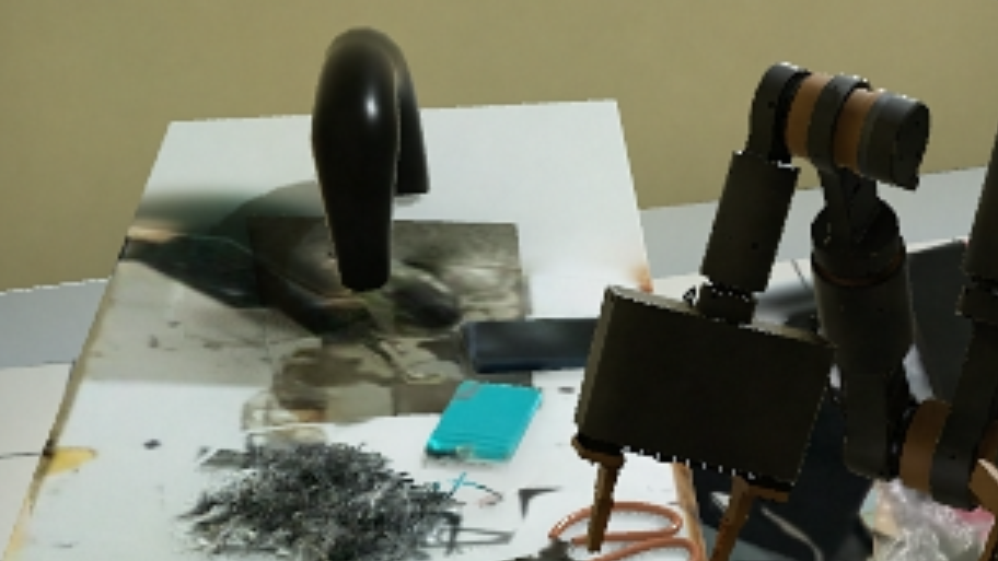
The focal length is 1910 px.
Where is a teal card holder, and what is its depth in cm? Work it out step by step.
Position in the image: (477, 418)
Endpoints: (440, 419), (528, 428)
Size in pixels = √((528 − 440)² + (428 − 419)²) = 88 px
Real size ≈ 7.1 cm
Depth = focal length × real size ÷ size in pixels = 1910 × 7.1 ÷ 88 = 154.1 cm
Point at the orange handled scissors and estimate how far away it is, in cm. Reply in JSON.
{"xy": [556, 552], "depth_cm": 135.5}
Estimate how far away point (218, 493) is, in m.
1.440
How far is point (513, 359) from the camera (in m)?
1.605
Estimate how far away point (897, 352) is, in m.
1.247
